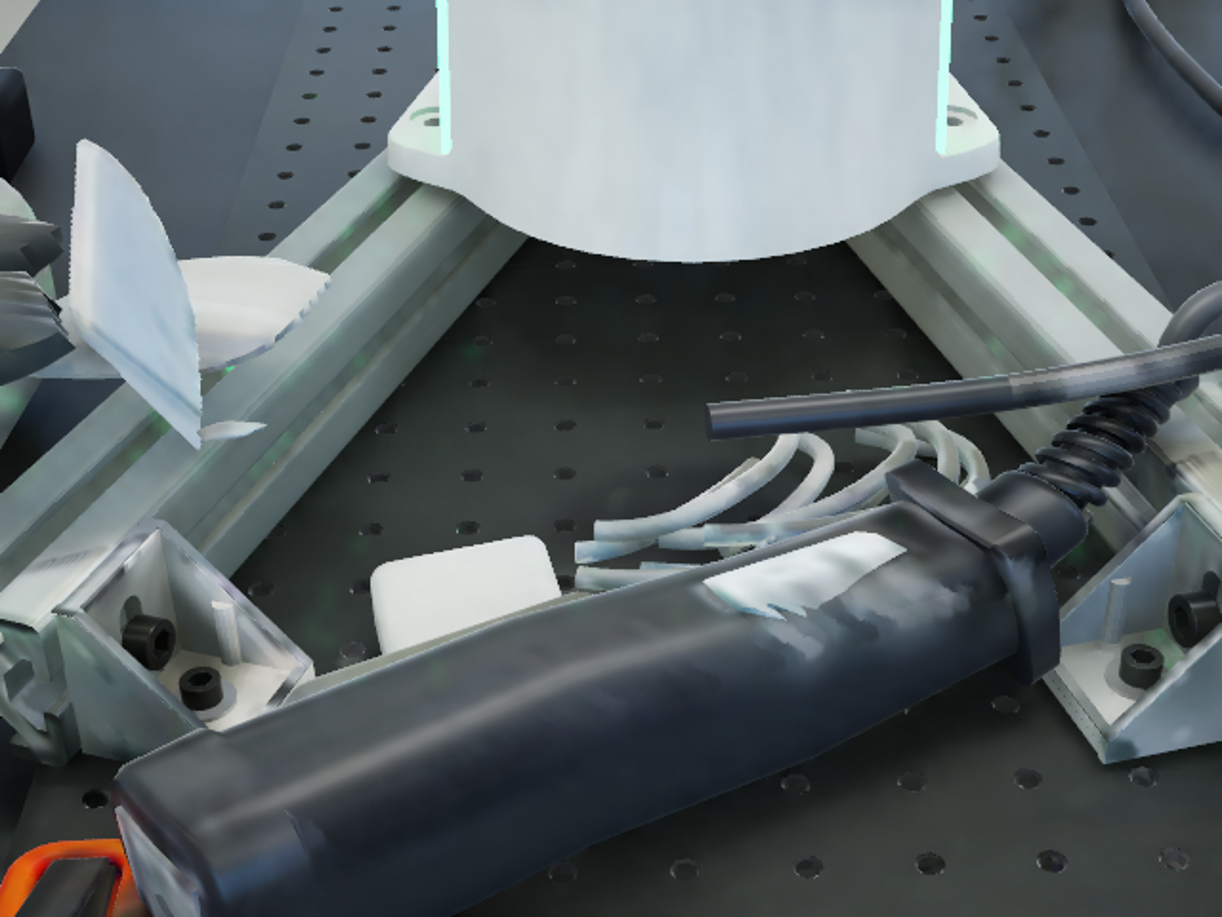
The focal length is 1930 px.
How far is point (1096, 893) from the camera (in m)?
0.394
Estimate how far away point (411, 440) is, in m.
0.545
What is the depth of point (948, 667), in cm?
41.8
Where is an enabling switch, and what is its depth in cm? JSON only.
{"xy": [283, 816], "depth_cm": 34.4}
